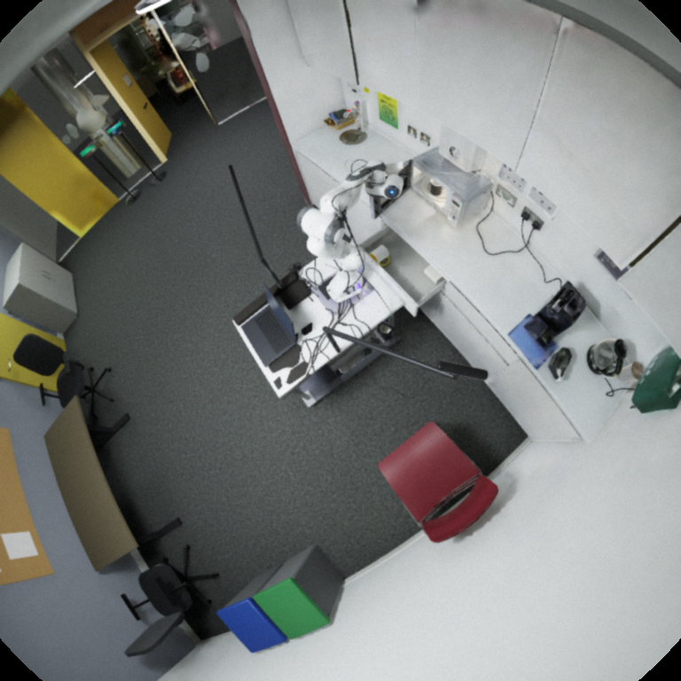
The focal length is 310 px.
In this photo, of the white panel at (473, 73) and the laptop at (264, 325), the one closer to the camera is the white panel.
Straight-line distance, the white panel at (473, 73) to the black coffee machine at (563, 300): 1.1m.
Pixel (349, 168) is at a depth of 2.0m.
